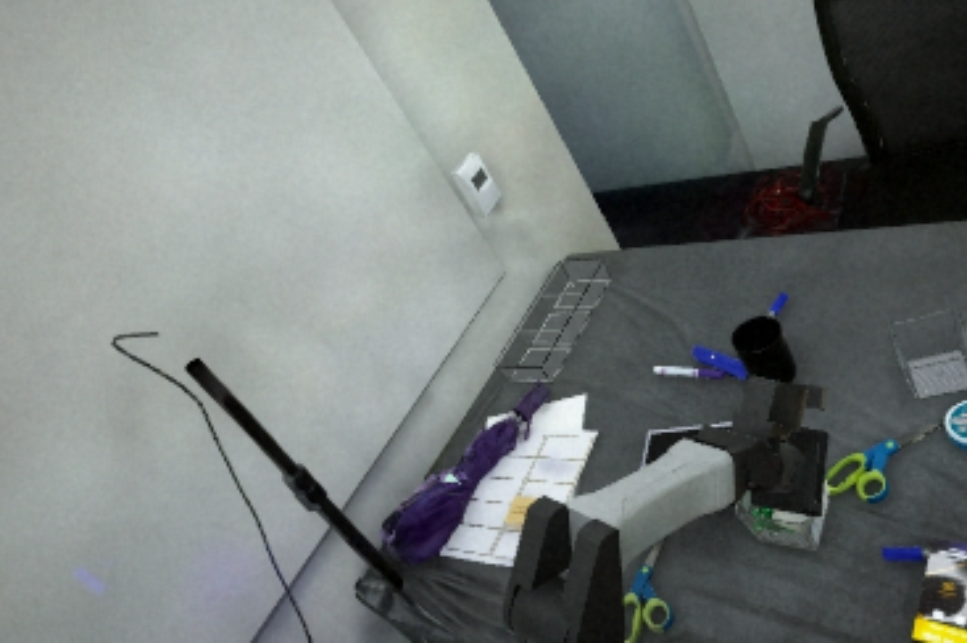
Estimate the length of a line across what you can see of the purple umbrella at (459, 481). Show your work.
True size ≈ 42.0 cm
Endpoints: (392, 558), (545, 386)
Size in the image = √((545 - 392)² + (558 - 386)²) = 230 px
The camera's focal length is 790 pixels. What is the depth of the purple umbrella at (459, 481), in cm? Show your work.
Depth = focal length × true size / size in the image = 790 × 42.0 / 230 = 144.3 cm
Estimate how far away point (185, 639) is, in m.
1.181
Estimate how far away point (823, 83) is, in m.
2.645
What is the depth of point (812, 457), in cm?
92.2
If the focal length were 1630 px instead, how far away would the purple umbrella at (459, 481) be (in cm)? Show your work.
Depth = focal length × true size / size in the image = 1630 × 42.0 / 230 = 297.7 cm
